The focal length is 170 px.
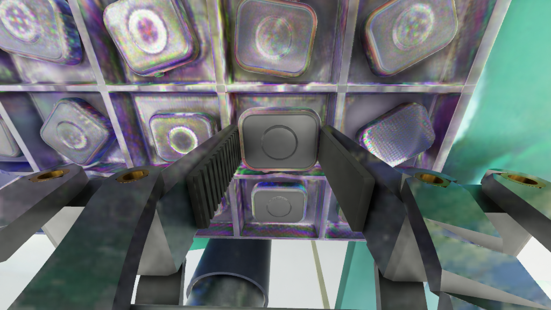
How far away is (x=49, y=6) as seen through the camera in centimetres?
10.0

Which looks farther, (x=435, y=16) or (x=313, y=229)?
(x=313, y=229)

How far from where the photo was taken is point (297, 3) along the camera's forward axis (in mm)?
97

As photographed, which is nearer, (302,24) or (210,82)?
(302,24)

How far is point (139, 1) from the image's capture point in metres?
0.10

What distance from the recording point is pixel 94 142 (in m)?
0.13

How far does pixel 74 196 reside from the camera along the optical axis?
3.9 centimetres

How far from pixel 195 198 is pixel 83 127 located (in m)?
0.14

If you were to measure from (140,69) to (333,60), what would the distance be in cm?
12.5

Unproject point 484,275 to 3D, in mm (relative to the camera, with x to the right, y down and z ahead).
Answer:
(23, 13, 19)

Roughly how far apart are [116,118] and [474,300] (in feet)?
0.55

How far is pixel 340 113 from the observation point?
0.11 meters

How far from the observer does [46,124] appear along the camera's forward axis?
0.416 ft

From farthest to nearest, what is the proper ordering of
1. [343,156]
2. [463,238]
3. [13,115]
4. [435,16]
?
[13,115]
[435,16]
[343,156]
[463,238]

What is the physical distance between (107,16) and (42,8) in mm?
37

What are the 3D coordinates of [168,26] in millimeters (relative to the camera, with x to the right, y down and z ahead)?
(-63, -75, 102)

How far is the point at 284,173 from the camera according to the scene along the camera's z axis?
0.446 feet

